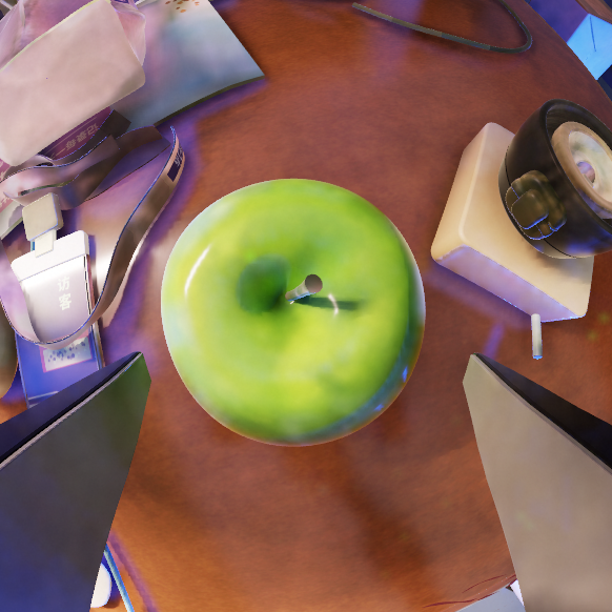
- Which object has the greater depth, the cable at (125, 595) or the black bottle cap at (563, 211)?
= cable
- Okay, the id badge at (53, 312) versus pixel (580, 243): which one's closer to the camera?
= pixel (580, 243)
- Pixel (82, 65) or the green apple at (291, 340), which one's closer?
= green apple at (291, 340)
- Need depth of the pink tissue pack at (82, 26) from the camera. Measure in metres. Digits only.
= 0.088
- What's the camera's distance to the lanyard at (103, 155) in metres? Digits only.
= 0.145
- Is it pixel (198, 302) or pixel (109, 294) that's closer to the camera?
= pixel (198, 302)
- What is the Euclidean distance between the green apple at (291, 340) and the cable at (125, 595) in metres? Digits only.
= 0.186
